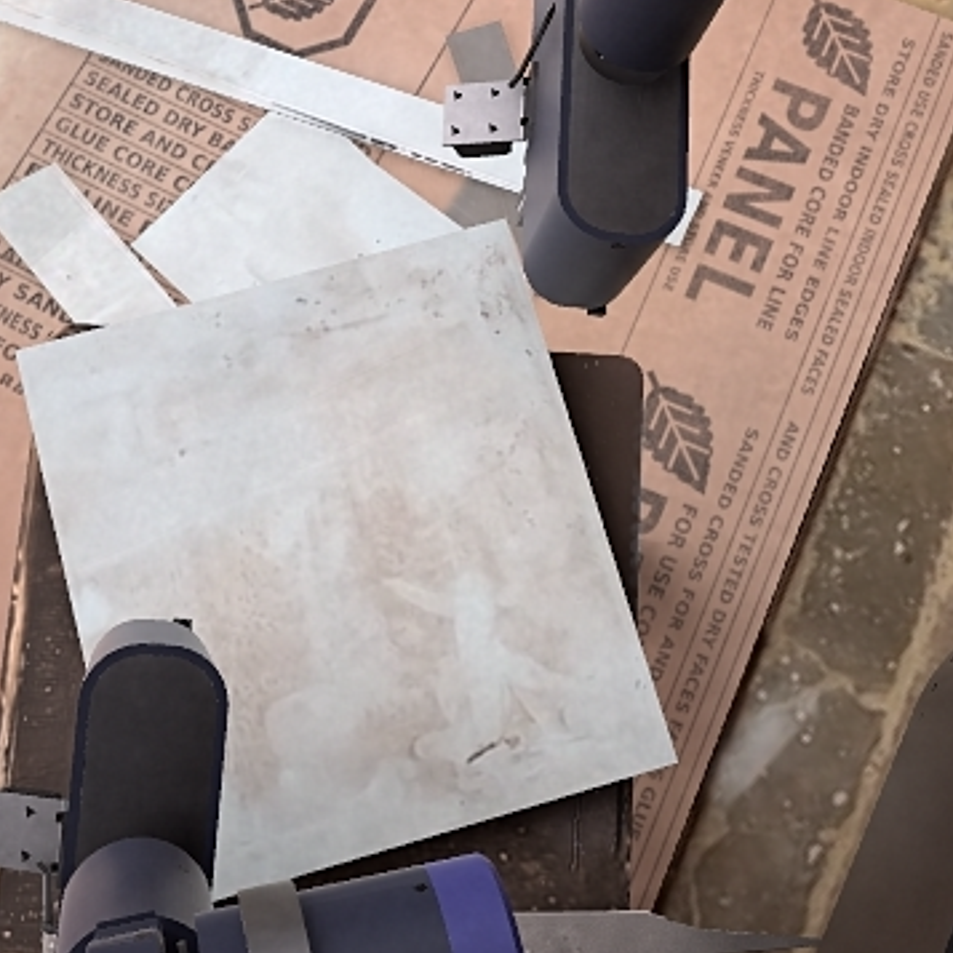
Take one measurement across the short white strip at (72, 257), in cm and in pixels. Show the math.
Actual span ~ 6.8 cm
Endpoints: (42, 283), (109, 227)
Apparent span = sqrt((109 - 42)**2 + (283 - 227)**2) = 87 px
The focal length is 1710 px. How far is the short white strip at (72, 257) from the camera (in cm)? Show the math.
Distance from the camera = focal length * actual span / apparent span = 1710 * 6.8 / 87 = 133.7 cm
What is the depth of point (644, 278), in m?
1.337
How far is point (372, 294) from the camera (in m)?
0.817
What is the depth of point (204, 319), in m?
0.813
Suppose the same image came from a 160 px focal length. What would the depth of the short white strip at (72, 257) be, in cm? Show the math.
Distance from the camera = focal length * actual span / apparent span = 160 * 6.8 / 87 = 12.5 cm
